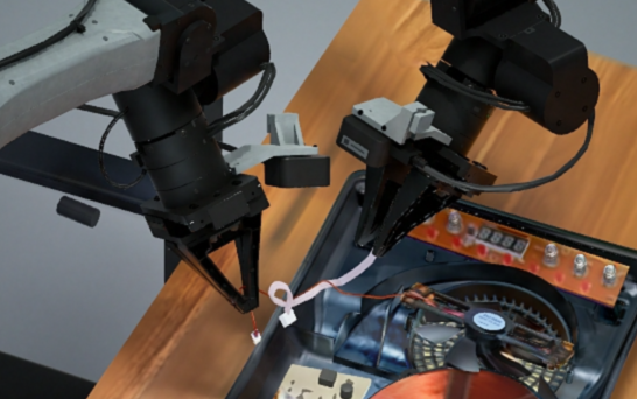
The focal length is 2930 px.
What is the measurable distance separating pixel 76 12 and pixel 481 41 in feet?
1.128

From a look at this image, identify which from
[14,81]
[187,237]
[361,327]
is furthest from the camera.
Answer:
[361,327]

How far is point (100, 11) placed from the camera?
208.6cm

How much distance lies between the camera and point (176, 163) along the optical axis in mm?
2175

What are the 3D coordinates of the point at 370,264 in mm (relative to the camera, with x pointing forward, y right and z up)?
(2354, 42, -52)

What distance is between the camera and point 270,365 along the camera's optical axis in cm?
228.0

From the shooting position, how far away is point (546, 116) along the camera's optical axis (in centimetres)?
220.6

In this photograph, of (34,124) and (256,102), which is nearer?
(34,124)

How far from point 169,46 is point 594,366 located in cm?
44.9

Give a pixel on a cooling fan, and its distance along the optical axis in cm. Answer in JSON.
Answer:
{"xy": [482, 333], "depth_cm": 228.9}

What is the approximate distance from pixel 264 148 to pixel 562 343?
28.9 centimetres

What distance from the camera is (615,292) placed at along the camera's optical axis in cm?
233.6

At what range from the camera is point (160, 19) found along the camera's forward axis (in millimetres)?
2091

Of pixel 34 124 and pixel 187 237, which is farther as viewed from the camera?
pixel 187 237

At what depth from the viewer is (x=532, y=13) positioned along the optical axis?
7.350ft

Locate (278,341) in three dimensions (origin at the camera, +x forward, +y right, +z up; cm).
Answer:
(229.2, -3.2, -11.1)

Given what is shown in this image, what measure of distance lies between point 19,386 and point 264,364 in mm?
465

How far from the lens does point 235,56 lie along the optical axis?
2205mm
